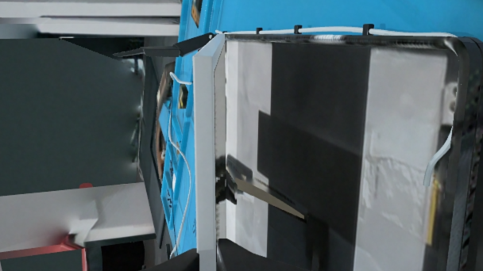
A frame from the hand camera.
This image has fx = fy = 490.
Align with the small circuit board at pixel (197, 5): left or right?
Left
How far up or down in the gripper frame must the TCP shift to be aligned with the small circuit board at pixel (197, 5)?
7.0 centimeters up
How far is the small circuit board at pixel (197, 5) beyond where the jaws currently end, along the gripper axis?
26.8 centimeters
